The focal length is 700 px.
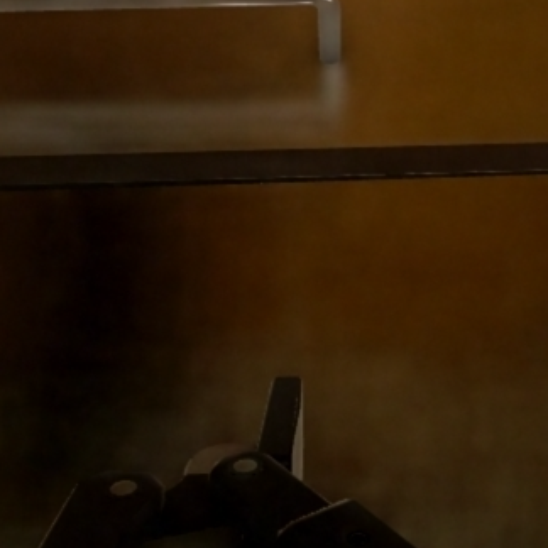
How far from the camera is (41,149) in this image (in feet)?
1.027

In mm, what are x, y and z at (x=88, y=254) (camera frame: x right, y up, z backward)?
(-71, 7, -281)

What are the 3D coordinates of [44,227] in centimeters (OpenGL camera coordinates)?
(-9.0, 1.8, -29.0)

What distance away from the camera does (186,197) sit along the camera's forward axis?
293 millimetres

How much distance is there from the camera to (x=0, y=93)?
334mm

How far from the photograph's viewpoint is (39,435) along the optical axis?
24.1cm

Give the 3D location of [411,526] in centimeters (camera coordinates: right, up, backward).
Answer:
(4.3, -7.8, -21.3)

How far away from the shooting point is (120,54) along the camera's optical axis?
343 millimetres

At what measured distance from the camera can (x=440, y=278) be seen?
26.1 centimetres

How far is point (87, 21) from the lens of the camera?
1.177ft

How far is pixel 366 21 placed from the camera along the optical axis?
345 millimetres

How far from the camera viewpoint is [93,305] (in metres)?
0.267
